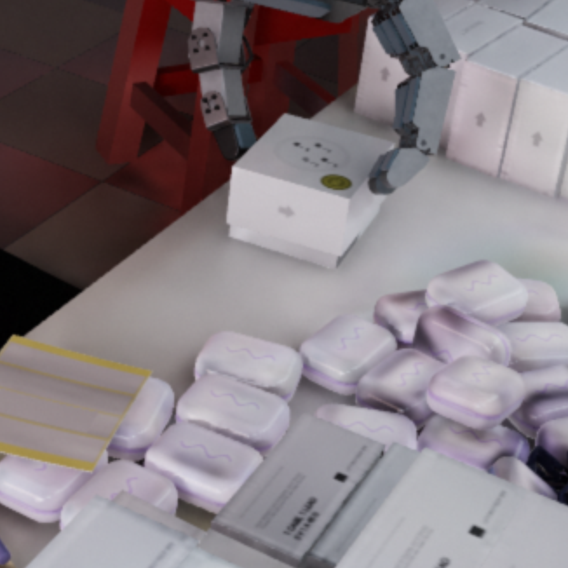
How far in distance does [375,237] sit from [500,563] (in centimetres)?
56.4

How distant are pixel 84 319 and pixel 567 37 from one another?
20.07 inches

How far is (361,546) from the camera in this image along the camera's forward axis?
0.626 m

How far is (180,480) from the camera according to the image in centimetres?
89.1

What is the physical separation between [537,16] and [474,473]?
746 millimetres

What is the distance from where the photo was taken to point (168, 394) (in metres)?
0.947

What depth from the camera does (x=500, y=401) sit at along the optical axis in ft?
3.095

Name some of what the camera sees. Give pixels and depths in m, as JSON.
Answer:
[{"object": "lilac case", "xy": [483, 406], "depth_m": 0.938}, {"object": "white box", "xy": [283, 176], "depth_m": 1.112}]

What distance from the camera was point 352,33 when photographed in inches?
100.52

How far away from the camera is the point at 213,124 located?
1.144 metres

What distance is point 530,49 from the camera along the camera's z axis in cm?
128.0

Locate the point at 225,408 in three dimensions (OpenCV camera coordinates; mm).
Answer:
(-34, 72, 940)

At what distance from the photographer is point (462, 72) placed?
4.109 feet

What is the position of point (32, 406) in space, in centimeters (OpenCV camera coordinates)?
(-14.4, 7.0, 91.5)

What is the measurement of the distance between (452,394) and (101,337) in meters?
0.231
